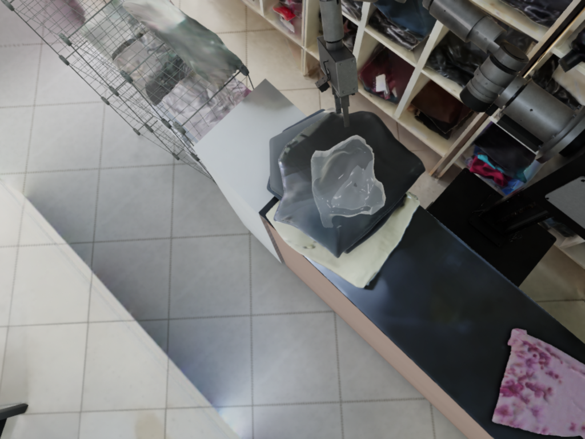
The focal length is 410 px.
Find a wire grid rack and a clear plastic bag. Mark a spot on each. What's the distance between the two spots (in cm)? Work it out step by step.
Wire grid rack: pixel (67, 41), depth ≈ 143.6 cm
Clear plastic bag: pixel (331, 184), depth ≈ 103.1 cm
Gap in the image plane ≈ 104.8 cm
Depth gap = 143.6 - 103.1 = 40.5 cm
Total distance = sqrt(gap in the image plane^2 + depth gap^2) = sqrt(104.8^2 + 40.5^2) = 112.4 cm
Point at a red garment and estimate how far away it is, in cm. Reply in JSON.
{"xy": [283, 16], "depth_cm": 215.1}
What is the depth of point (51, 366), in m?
2.060
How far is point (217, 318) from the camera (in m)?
2.084
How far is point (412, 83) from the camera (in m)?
1.756
